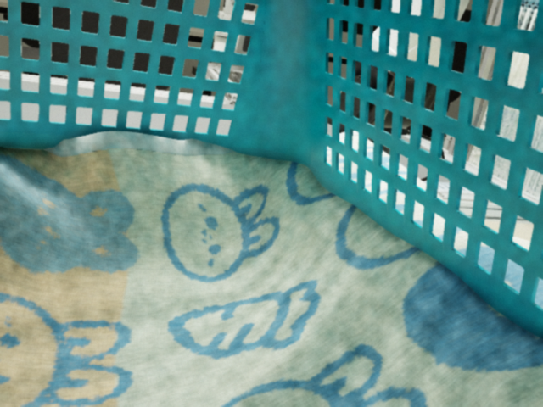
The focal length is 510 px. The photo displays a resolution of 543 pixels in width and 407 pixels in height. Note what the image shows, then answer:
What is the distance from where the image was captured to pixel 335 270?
19.6cm

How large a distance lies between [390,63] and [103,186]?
125 mm

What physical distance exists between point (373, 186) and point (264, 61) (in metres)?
0.08

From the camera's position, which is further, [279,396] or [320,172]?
[320,172]

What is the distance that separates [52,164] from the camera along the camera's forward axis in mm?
221

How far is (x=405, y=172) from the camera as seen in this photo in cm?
24.2

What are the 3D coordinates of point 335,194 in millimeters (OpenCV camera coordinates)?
(29, -4, 230)

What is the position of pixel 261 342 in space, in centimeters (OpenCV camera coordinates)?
(-0.3, 4.9, 18.3)

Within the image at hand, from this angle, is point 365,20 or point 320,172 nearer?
point 365,20

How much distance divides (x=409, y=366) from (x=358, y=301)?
0.04 metres

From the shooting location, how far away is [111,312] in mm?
196

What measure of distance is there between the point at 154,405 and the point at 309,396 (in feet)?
0.17

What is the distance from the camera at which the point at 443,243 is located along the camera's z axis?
166mm

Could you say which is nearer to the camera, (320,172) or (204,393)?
(204,393)

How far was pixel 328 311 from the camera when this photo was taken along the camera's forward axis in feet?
0.59

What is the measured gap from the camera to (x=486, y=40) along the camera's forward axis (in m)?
0.13

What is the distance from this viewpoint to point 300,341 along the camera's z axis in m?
0.17
